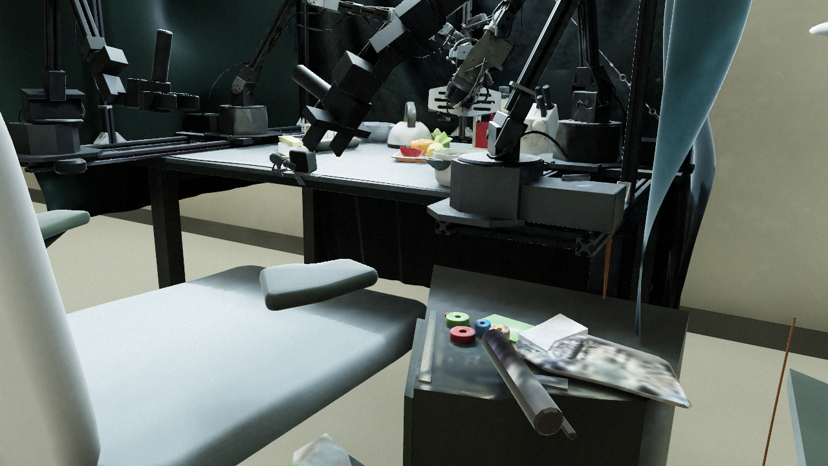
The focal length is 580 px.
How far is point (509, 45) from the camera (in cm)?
104.5
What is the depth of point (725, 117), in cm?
208.7
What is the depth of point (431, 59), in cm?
177.2
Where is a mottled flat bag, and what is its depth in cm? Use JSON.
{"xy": [567, 347], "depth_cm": 73.8}
